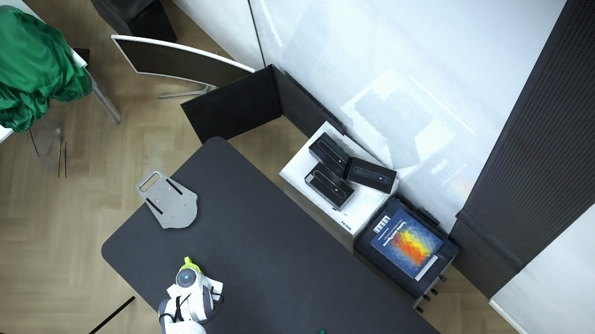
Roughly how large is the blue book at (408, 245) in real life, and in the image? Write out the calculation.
Real size ~ 24.0 cm
Opposite edges: (384, 225), (428, 261)
Size in pixels = sqrt((428 - 384)**2 + (261 - 225)**2) = 57 px
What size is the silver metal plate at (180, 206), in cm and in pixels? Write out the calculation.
Real size ~ 28.8 cm
Opposite edges: (146, 175), (191, 224)
Size in pixels = sqrt((191 - 146)**2 + (224 - 175)**2) = 67 px
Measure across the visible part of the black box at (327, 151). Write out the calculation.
Real size ~ 17.8 cm
Opposite edges: (315, 140), (345, 168)
Size in pixels = sqrt((345 - 315)**2 + (168 - 140)**2) = 41 px
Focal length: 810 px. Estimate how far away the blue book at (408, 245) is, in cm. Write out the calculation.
Depth = focal length * real size / size in pixels = 810 * 24.0 / 57 = 341.1 cm
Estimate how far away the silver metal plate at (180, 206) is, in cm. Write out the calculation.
Depth = focal length * real size / size in pixels = 810 * 28.8 / 67 = 348.2 cm
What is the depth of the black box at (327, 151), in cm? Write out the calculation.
Depth = focal length * real size / size in pixels = 810 * 17.8 / 41 = 351.7 cm
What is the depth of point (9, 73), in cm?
344.9
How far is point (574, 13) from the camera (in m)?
1.588
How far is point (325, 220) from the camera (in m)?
3.658
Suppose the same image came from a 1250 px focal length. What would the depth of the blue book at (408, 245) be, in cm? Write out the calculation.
Depth = focal length * real size / size in pixels = 1250 * 24.0 / 57 = 526.3 cm
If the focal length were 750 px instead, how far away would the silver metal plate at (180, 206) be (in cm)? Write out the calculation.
Depth = focal length * real size / size in pixels = 750 * 28.8 / 67 = 322.4 cm
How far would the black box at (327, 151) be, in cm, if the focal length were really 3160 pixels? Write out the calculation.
Depth = focal length * real size / size in pixels = 3160 * 17.8 / 41 = 1371.9 cm
